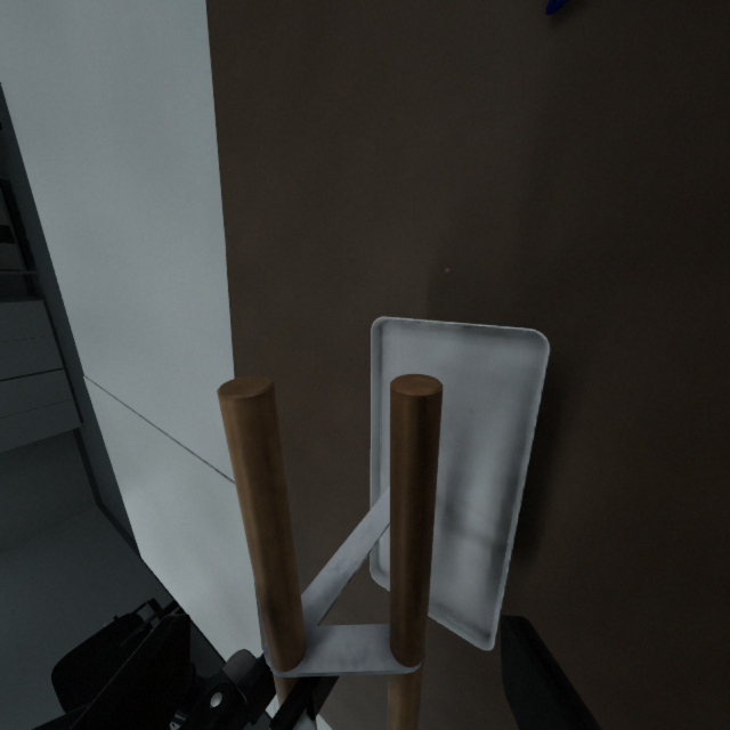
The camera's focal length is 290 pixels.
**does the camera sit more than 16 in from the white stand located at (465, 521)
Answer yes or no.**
no

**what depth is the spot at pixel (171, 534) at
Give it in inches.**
33 in

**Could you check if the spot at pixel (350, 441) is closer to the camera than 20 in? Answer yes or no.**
yes

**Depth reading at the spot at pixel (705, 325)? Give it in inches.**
6 in

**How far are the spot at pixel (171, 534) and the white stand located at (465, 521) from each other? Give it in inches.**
38 in

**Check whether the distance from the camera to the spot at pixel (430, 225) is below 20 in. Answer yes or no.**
yes

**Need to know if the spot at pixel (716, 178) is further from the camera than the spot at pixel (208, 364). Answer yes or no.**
no

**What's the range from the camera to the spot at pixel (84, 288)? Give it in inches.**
27 in

